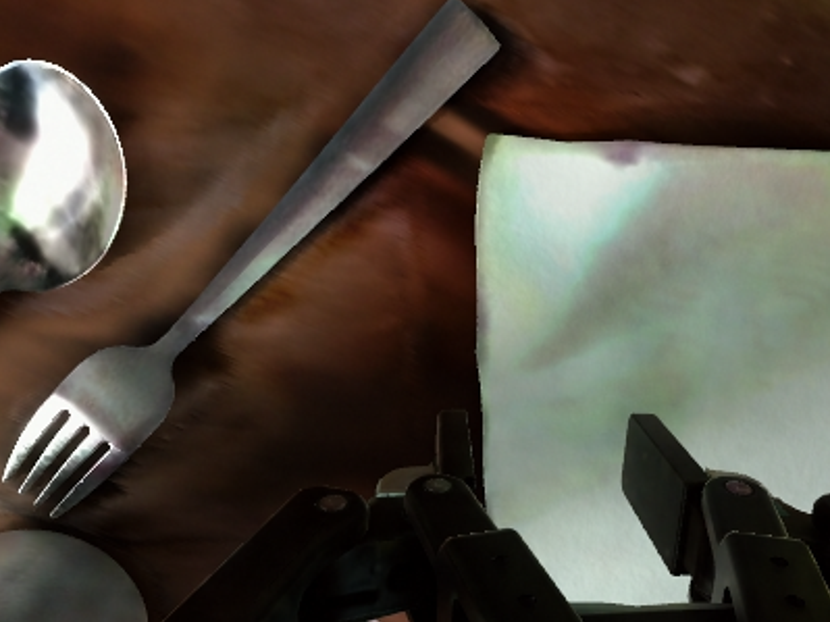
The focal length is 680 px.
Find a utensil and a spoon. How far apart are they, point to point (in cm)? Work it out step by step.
Utensil: at (127, 390), depth ≈ 19.1 cm
Spoon: at (53, 127), depth ≈ 17.1 cm
Difference in the image plane ≈ 6.8 cm
Depth difference = 19.1 - 17.1 = 2.0 cm
Total distance = sqrt(difference in the image plane^2 + depth difference^2) = sqrt(6.8^2 + 2.0^2) = 7.1 cm
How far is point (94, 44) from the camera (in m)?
0.18
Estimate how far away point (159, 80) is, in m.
0.18
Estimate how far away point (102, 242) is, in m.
0.18
